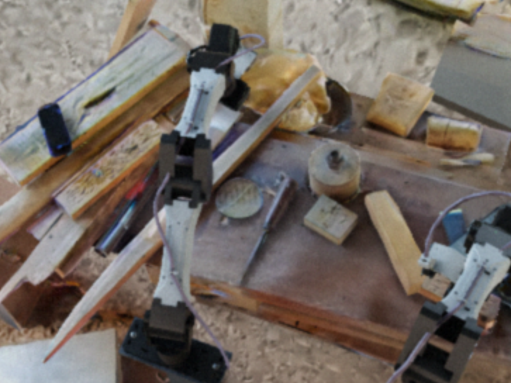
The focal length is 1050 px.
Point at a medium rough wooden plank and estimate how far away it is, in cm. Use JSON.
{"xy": [134, 148], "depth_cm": 220.4}
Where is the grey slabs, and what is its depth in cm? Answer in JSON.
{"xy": [85, 376], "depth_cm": 277.1}
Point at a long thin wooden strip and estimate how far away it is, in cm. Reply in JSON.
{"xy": [87, 306], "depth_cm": 208.7}
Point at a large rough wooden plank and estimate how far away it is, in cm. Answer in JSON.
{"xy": [161, 58], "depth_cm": 226.5}
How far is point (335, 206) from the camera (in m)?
2.108
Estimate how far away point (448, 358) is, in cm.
152.8
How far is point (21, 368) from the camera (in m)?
2.845
